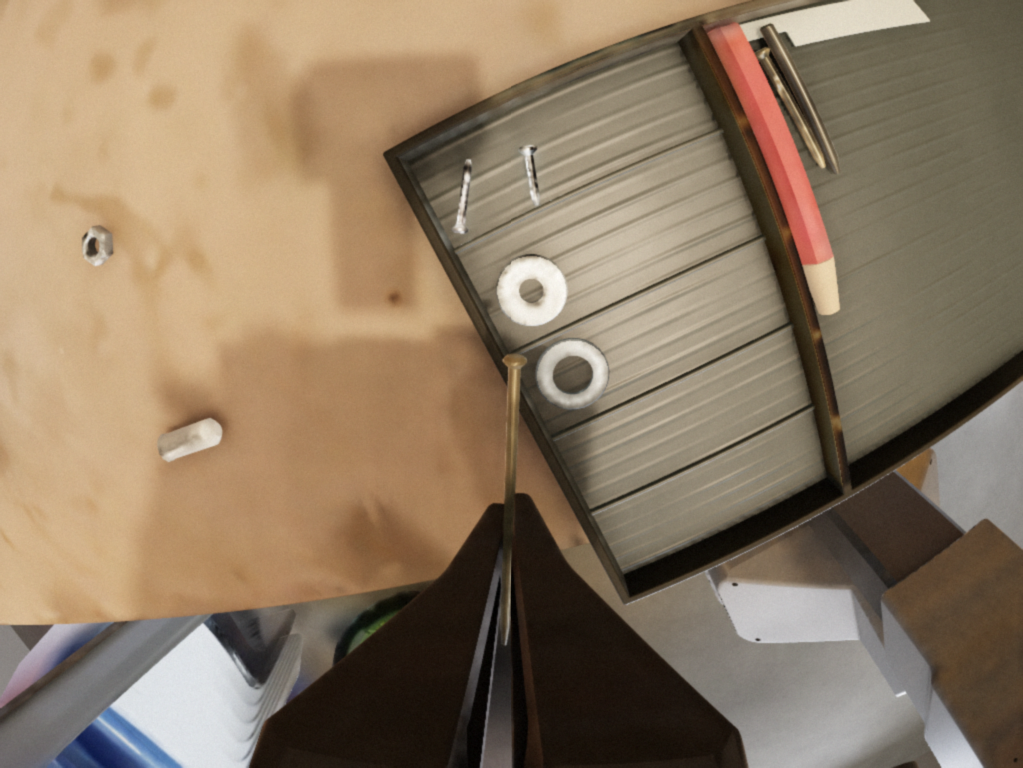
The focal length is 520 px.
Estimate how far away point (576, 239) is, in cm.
13.1
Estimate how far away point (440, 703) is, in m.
0.047
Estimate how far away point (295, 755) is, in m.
0.037
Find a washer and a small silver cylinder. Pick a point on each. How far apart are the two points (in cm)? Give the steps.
Washer: at (552, 298), depth ≈ 13.4 cm
Small silver cylinder: at (212, 429), depth ≈ 14.6 cm
Offset in the image plane ≈ 11.1 cm
Depth offset = 14.6 - 13.4 = 1.2 cm
Straight-line distance = √(offset in the image plane² + depth offset²) = √(11.1² + 1.2²) = 11.2 cm
